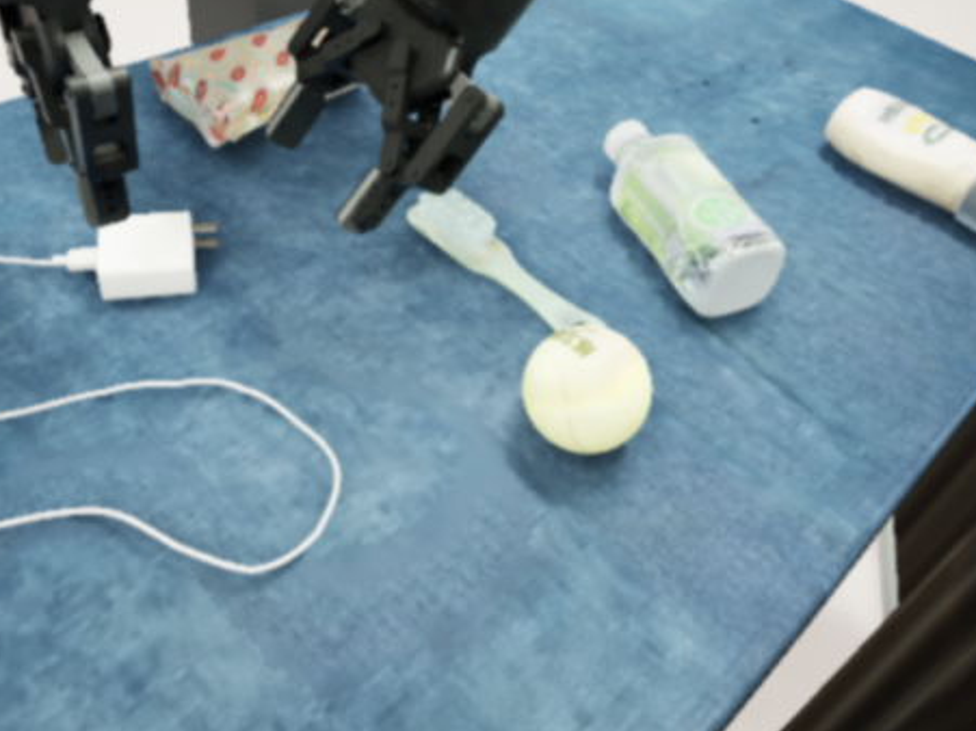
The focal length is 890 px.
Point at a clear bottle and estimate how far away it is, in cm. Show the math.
Position in the image: (715, 245)
Opposite edges: (623, 147), (759, 300)
Size in pixels = √((759 - 623)² + (300 - 147)²) = 205 px
Actual size ≈ 13.2 cm
Distance from the camera = focal length × actual size / size in pixels = 890 × 13.2 / 205 = 57.3 cm
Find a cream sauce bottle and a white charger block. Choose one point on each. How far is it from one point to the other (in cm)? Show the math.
Cream sauce bottle: at (890, 135), depth ≈ 65.7 cm
White charger block: at (135, 262), depth ≈ 49.4 cm
Difference in the image plane ≈ 50.9 cm
Depth difference = 65.7 - 49.4 = 16.3 cm
Straight-line distance = √(difference in the image plane² + depth difference²) = √(50.9² + 16.3²) = 53.4 cm
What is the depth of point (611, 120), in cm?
70.6
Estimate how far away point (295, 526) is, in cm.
41.8
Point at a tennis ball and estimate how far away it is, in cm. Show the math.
Position in the image: (587, 394)
Opposite edges: (586, 324), (586, 453)
Size in pixels = 453 - 324 = 129 px
Actual size ≈ 6.4 cm
Distance from the camera = focal length × actual size / size in pixels = 890 × 6.4 / 129 = 44.2 cm
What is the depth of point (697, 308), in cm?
54.3
